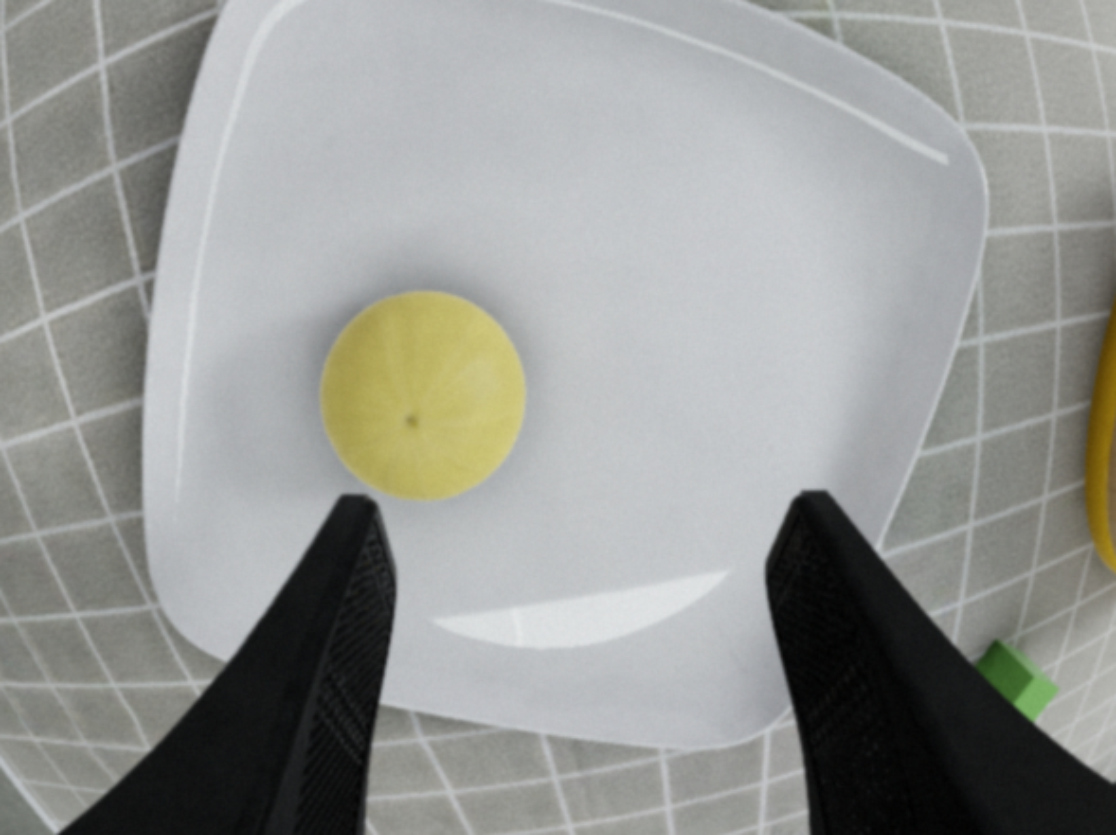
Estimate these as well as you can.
1. For the yellow steamed bun located at x=406, y=370, is its width over 0.07 m?
nope
2. Let me know the depth of the yellow steamed bun located at x=406, y=370. Report lengths in m.
Depth: 0.138 m.
